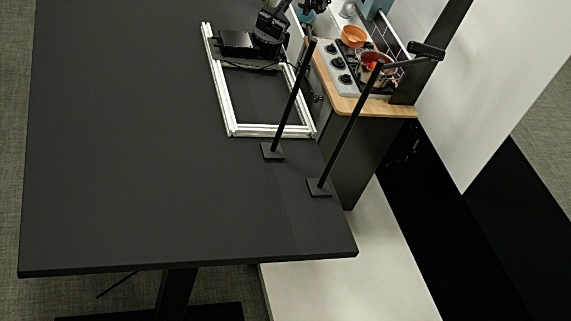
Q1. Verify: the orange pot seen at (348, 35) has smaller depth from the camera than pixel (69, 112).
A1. no

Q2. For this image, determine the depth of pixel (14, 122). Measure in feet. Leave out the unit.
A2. 6.8

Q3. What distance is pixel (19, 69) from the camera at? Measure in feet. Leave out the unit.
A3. 7.5

